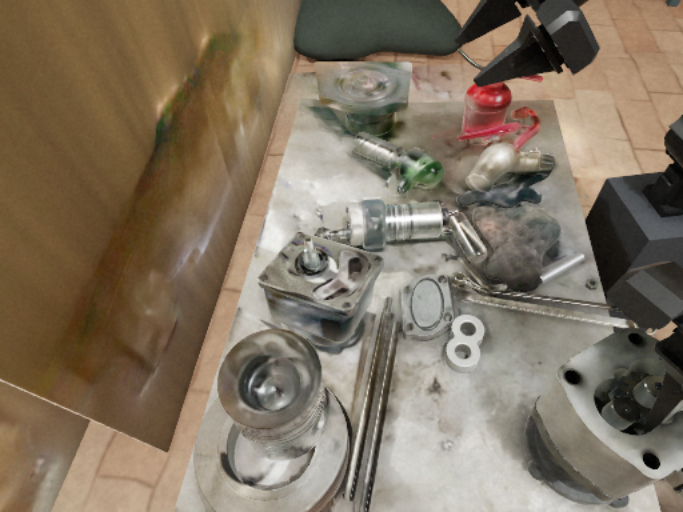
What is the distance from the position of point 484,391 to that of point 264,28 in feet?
3.60

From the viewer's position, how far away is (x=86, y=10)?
0.49 metres

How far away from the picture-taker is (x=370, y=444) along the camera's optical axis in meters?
0.48

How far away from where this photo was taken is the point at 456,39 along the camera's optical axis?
49.1 cm

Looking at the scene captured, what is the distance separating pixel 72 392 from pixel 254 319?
0.769ft

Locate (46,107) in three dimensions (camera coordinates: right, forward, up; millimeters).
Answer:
(-312, 445, 157)

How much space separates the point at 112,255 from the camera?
57.4 centimetres

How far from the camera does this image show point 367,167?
794 millimetres

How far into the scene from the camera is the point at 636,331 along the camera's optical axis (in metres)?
0.34

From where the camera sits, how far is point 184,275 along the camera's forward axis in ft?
2.60

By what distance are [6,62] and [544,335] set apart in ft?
2.19

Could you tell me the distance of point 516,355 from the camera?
54.0cm

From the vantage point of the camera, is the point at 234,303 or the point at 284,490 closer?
the point at 284,490

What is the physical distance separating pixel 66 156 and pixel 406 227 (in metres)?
0.45

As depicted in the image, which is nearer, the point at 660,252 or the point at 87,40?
the point at 87,40

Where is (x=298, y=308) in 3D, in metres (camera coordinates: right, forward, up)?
(-0.053, 0.516, -0.065)

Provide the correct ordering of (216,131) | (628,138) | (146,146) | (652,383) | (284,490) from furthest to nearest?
1. (628,138)
2. (216,131)
3. (146,146)
4. (284,490)
5. (652,383)

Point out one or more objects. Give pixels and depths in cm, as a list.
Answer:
- silver spanner [468,295]: 59.5 cm
- silver cylindrical component [368,218]: 62.5 cm
- grey piston [276,420]: 36.4 cm
- grey cover plate [418,319]: 56.6 cm
- grey pump housing [614,472]: 30.8 cm
